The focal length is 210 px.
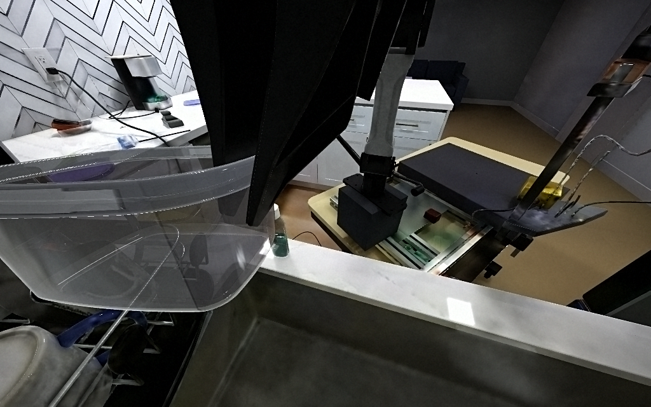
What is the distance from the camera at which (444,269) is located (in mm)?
574

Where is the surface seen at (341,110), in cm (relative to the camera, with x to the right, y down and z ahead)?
(0.8, -5.0, 11.4)

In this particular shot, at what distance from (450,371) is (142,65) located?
1.752 meters

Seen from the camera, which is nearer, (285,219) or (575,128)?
(575,128)

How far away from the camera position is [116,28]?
1165 millimetres

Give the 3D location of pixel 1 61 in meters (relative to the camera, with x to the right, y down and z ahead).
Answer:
(-1.306, -0.573, 0.849)

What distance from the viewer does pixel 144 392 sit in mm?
262

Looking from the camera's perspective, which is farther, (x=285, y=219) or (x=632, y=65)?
(x=285, y=219)

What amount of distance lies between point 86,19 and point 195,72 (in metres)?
1.746

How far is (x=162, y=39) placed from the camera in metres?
1.392

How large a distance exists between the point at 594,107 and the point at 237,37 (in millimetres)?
675

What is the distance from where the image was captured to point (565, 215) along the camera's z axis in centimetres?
61.7

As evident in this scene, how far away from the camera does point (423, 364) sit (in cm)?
44.7

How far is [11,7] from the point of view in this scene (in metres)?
0.847

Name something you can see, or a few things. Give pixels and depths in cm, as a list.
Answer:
- dish drying rack (133, 334): 20.1 cm
- coffee maker (137, 70): 111.2 cm

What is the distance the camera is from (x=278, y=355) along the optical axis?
0.493m

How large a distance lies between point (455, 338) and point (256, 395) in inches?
16.17

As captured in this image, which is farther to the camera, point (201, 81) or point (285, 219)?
point (285, 219)
